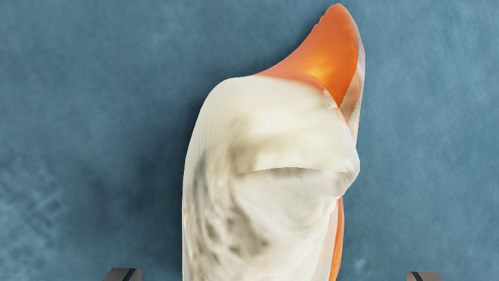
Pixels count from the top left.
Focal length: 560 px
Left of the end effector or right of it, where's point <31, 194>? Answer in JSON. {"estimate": "left"}
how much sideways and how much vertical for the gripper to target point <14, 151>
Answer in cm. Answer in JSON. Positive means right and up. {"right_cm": -7.4, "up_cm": 3.9}
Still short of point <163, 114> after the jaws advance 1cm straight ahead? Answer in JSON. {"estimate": true}
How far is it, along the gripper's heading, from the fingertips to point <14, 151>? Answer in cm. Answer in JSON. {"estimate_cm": 0.9}
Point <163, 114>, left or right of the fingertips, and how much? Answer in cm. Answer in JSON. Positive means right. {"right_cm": -3.5}
